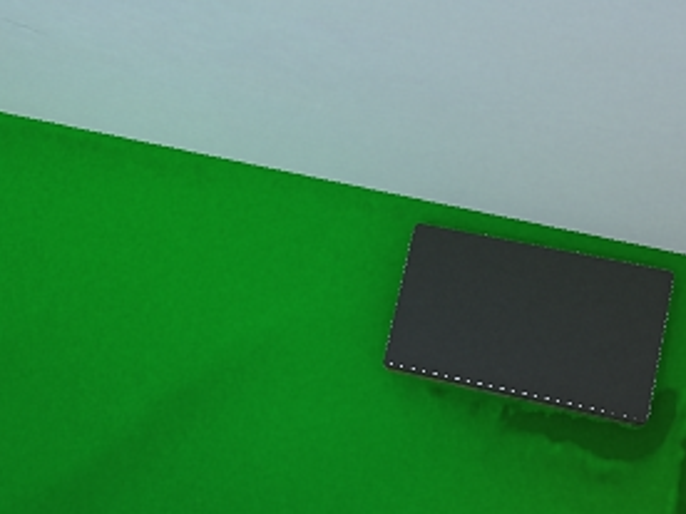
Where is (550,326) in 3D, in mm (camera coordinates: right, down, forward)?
(130, 44, 856)

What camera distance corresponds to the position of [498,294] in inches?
34.02

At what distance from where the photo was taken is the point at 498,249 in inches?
34.29

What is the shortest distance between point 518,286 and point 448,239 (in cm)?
5.4

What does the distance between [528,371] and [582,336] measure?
4.1 centimetres

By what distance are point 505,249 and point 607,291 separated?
68 millimetres

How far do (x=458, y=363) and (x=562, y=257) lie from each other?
0.10m

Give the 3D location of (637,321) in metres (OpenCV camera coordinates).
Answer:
(0.182, 0.040, 0.851)

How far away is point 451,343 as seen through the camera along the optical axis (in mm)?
860

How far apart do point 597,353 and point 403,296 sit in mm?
125

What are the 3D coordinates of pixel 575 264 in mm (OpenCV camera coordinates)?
(147, 4, 864)

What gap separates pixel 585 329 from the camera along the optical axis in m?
0.85

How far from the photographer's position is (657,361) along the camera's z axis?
84.5 cm

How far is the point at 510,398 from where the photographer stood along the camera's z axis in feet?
2.84

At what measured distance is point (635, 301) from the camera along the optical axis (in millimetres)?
854

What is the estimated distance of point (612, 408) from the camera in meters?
0.84

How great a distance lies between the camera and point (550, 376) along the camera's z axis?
2.784 ft

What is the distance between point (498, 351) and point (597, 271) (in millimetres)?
81
